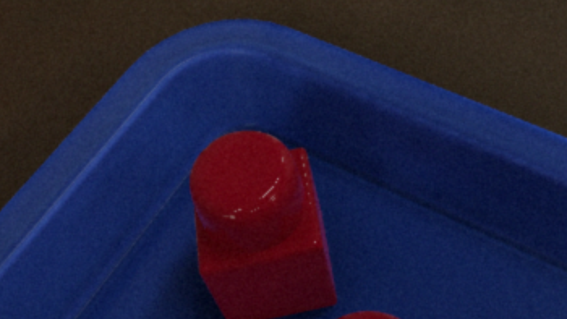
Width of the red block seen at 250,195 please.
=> 33 millimeters or so.
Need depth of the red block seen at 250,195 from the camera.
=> Approximately 197 millimeters.
